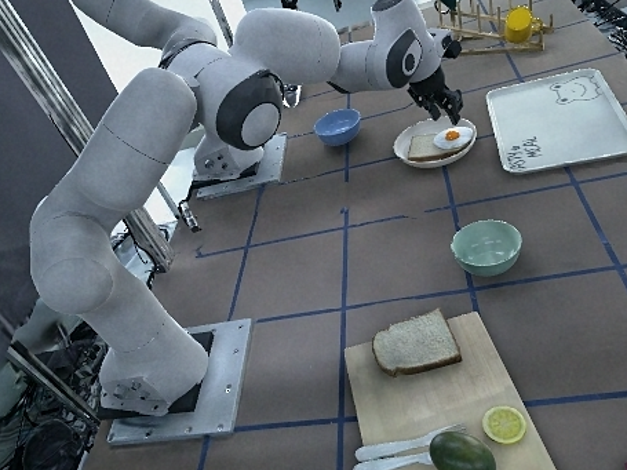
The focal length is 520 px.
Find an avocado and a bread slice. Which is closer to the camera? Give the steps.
Avocado: at (470, 465), depth ~ 64.6 cm
Bread slice: at (418, 334), depth ~ 87.1 cm
Depths: 64.6 < 87.1
Answer: avocado
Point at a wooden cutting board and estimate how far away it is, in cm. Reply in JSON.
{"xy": [473, 389], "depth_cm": 78.3}
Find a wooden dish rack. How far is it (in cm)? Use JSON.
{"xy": [459, 39], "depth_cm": 165.6}
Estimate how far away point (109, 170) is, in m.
0.70
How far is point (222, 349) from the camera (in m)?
1.02
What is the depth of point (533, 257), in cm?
94.6
